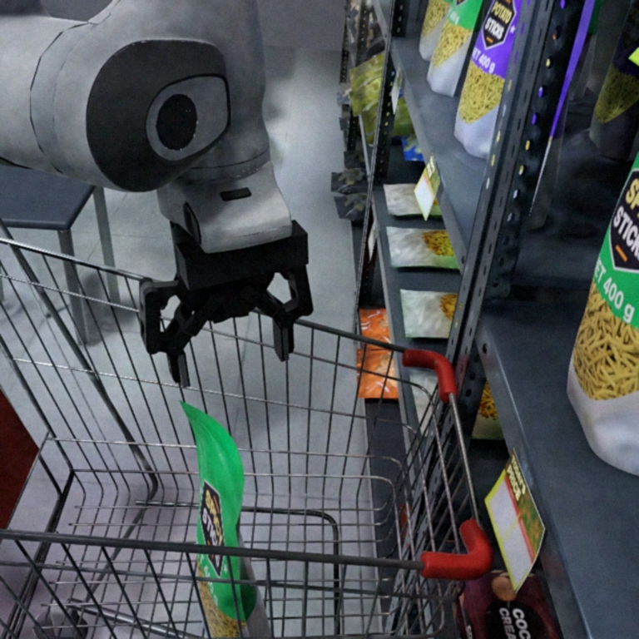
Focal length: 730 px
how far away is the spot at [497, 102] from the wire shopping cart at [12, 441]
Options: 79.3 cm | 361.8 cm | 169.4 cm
79.3 cm
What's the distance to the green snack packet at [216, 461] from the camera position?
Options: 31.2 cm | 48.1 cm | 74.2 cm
74.2 cm
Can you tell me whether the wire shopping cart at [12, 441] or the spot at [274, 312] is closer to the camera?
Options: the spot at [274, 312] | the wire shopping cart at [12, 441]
the spot at [274, 312]
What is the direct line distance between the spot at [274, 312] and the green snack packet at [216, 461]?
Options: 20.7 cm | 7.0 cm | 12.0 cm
20.7 cm
